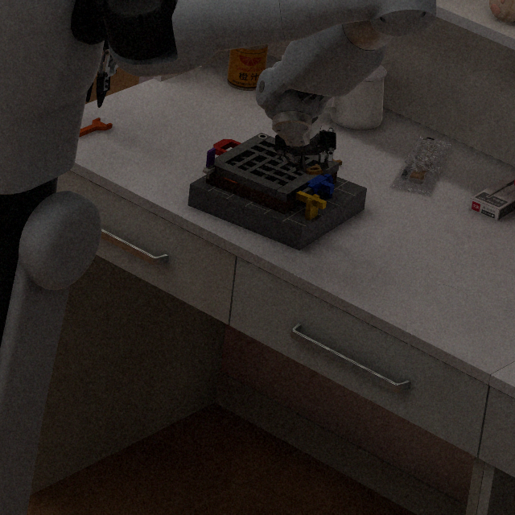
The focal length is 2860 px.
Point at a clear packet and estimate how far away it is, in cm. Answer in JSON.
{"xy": [422, 154], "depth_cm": 475.4}
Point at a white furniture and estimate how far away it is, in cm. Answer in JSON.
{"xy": [438, 400], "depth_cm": 426.5}
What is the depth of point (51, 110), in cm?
397.9
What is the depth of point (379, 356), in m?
4.322
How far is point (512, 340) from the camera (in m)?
4.269
